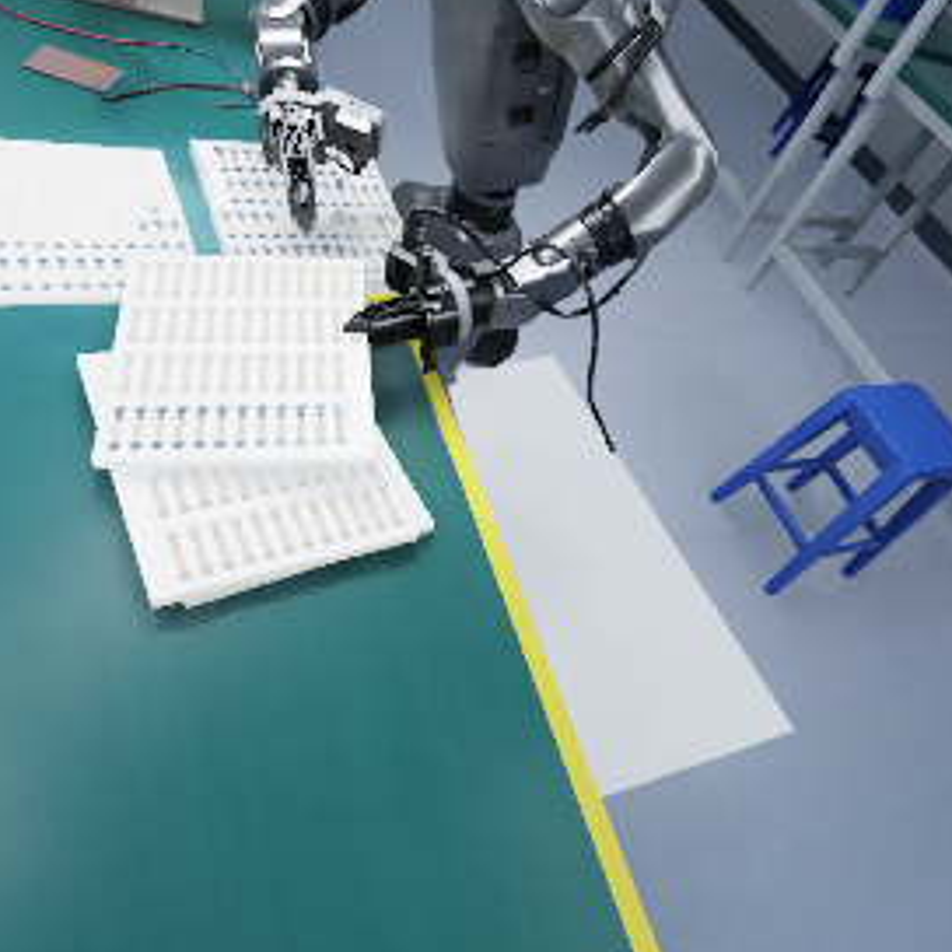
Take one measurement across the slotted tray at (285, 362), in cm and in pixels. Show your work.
True span ≈ 20.9 cm
Edge pixels: (112, 362), (366, 362)
Span in pixels = 366 − 112 = 254 px
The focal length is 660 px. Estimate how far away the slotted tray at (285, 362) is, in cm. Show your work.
Depth = focal length × true span ÷ span in pixels = 660 × 20.9 ÷ 254 = 54.3 cm
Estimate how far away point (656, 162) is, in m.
0.61
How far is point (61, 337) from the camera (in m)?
0.58
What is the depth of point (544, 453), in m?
1.75
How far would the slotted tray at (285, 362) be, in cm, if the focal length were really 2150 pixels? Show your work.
Depth = focal length × true span ÷ span in pixels = 2150 × 20.9 ÷ 254 = 176.9 cm
